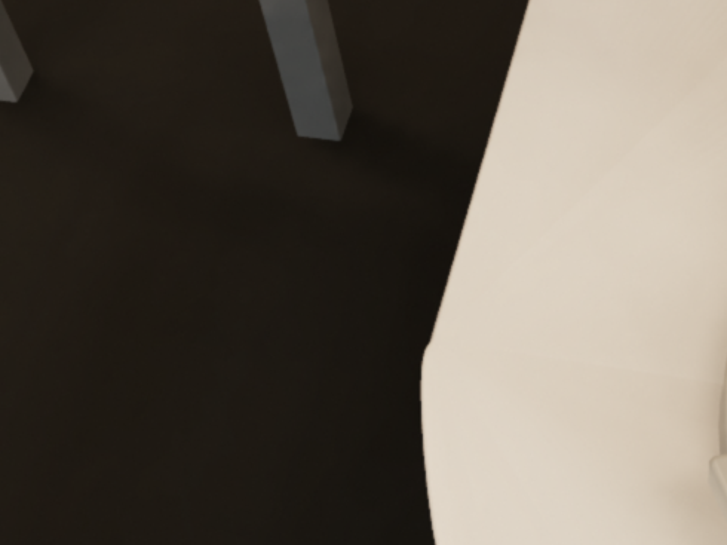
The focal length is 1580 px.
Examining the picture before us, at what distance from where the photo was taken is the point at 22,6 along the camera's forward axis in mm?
1118

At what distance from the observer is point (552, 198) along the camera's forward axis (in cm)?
33.5

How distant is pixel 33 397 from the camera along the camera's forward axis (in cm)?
92.3

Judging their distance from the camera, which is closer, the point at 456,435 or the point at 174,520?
the point at 456,435

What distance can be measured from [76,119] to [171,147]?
75 millimetres

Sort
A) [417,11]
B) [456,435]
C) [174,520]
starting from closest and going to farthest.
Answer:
[456,435], [174,520], [417,11]

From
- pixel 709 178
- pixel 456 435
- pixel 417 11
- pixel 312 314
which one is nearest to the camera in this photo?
pixel 456 435

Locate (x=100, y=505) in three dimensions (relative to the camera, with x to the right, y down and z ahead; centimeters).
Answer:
(-14.4, 12.7, 87.4)

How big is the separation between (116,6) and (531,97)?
795 mm

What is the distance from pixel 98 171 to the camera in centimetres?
101.6

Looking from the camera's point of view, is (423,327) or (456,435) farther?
(423,327)

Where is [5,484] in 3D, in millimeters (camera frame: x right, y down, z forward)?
(-200, 118, 891)

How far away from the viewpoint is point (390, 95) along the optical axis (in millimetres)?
1017

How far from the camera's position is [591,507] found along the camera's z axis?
0.292 m

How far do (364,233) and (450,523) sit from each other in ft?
2.179

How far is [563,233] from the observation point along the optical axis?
0.329 m

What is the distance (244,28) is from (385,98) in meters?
0.123

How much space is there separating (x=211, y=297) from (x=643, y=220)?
0.635 m

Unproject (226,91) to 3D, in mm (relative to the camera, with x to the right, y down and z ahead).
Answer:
(-91, -120, 1041)

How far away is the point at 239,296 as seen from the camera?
942 mm

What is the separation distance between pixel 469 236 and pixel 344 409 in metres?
0.561

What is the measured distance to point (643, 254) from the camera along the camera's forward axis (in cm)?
32.3
